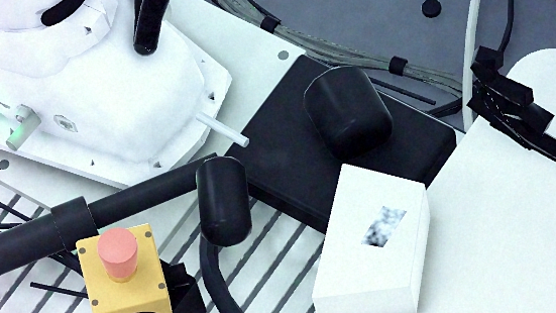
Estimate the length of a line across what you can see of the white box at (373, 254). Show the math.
True size ≈ 8.1 cm
Edges: (324, 243), (422, 265)
Apparent size = √((422 - 324)² + (265 - 243)²) = 100 px
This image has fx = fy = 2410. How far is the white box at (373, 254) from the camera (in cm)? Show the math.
Distance = focal length × true size / apparent size = 2410 × 8.1 / 100 = 195.2 cm
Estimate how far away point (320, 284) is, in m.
1.864
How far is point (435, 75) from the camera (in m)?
2.978
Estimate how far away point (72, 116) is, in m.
2.002
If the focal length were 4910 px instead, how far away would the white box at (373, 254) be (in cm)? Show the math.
Distance = focal length × true size / apparent size = 4910 × 8.1 / 100 = 397.7 cm
